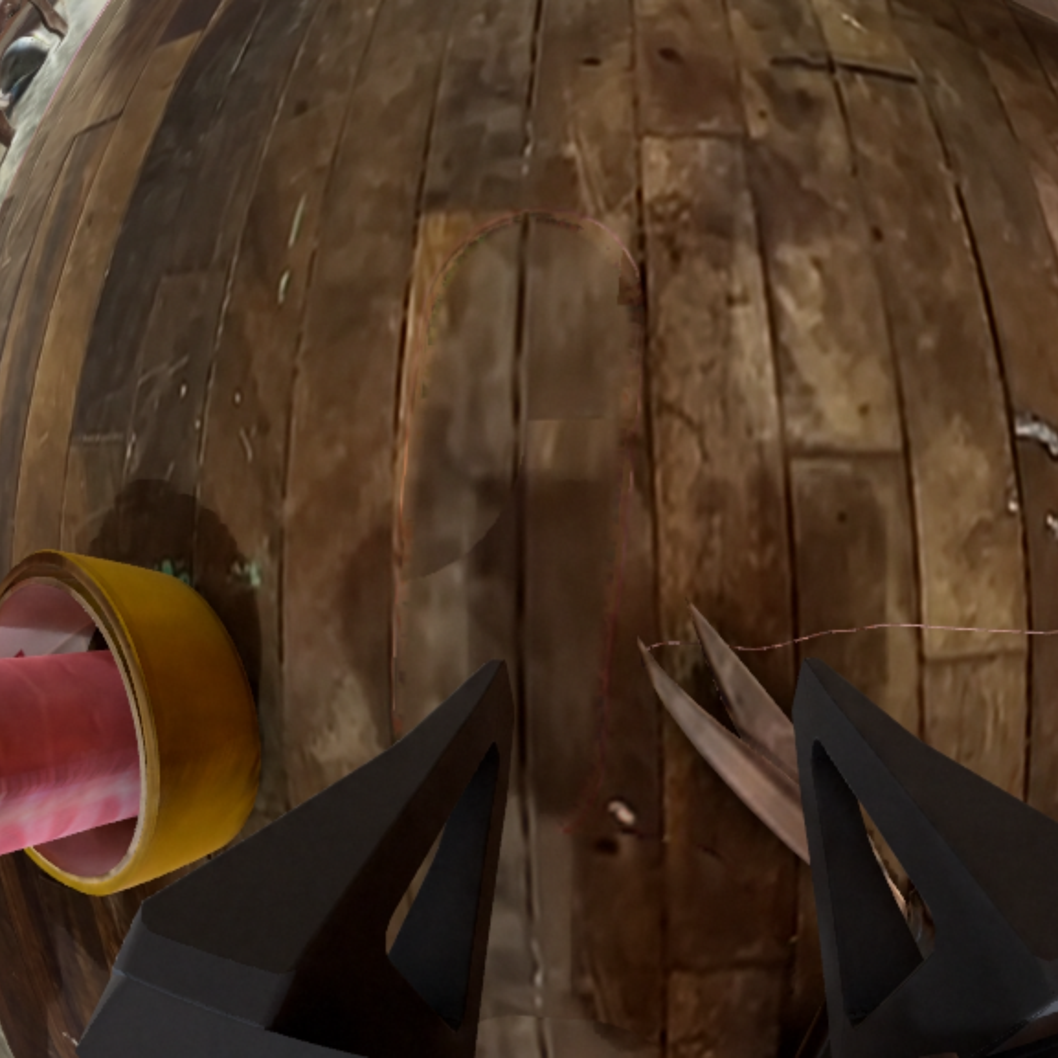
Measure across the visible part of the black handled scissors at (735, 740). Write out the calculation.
Real span ~ 2.2 cm
Edge pixels: (709, 762), (778, 705)
Apparent span = sqrt((778 - 709)**2 + (762 - 705)**2) = 89 px
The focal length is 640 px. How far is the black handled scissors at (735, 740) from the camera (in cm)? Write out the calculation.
Depth = focal length * real span / apparent span = 640 * 2.2 / 89 = 15.8 cm
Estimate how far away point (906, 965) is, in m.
0.075
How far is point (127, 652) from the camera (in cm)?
11.4
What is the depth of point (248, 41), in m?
0.196
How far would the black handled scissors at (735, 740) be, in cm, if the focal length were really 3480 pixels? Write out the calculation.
Depth = focal length * real span / apparent span = 3480 * 2.2 / 89 = 86.0 cm
